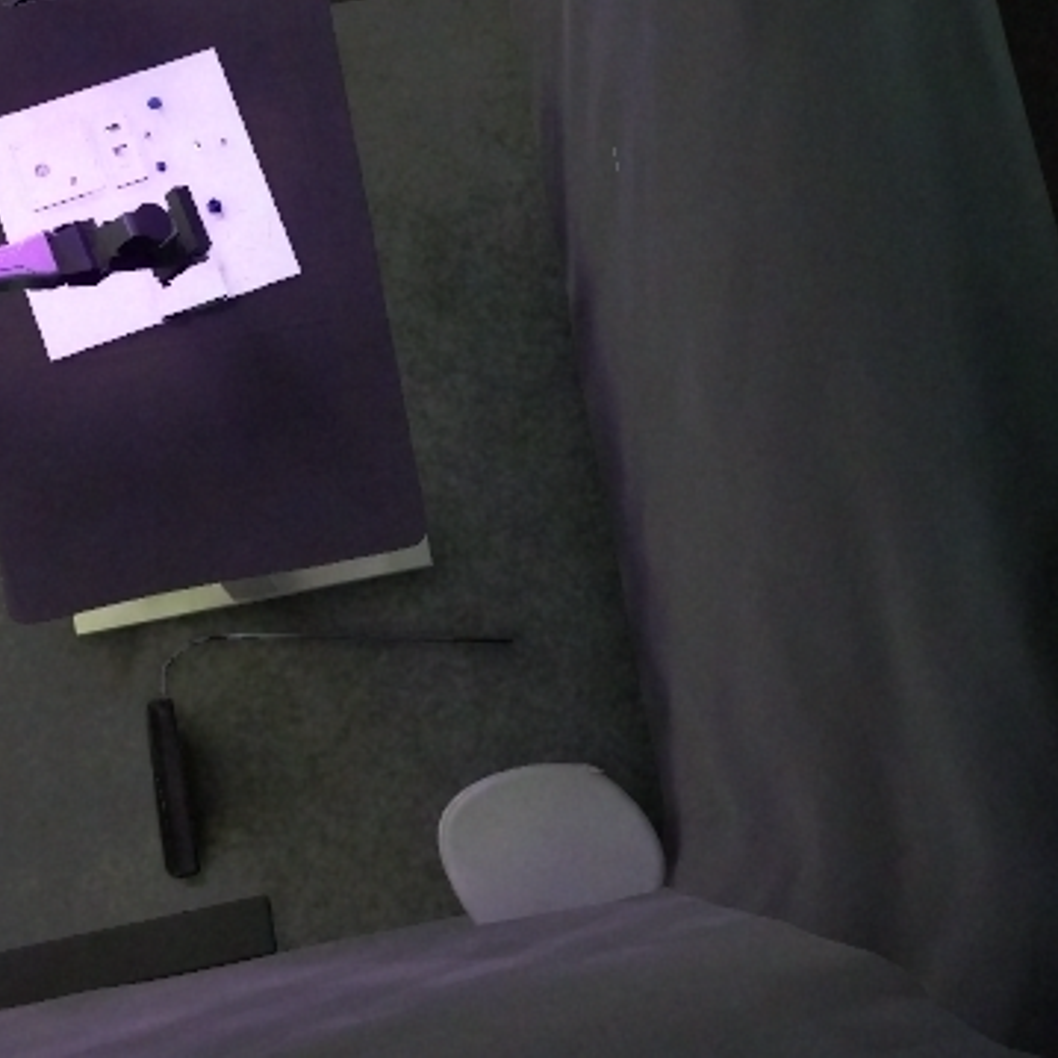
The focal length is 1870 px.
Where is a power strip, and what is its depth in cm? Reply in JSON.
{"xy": [163, 752], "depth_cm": 334.7}
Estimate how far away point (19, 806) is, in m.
3.326
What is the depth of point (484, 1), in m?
3.794
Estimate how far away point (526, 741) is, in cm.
346.6
